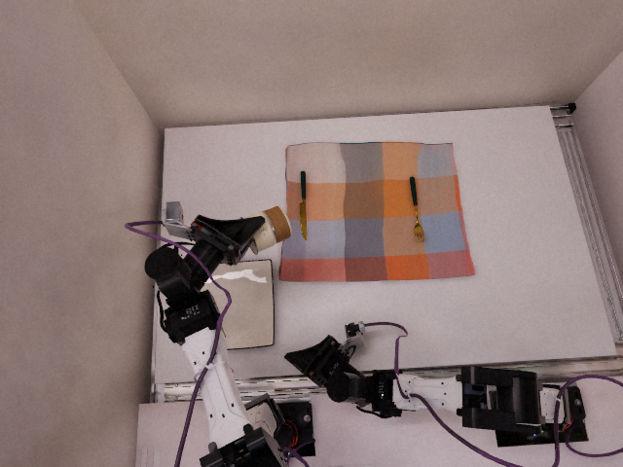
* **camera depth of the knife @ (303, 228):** 46.4 inches
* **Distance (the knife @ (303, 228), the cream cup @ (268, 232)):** 13.4 inches
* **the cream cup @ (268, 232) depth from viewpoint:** 33.2 inches
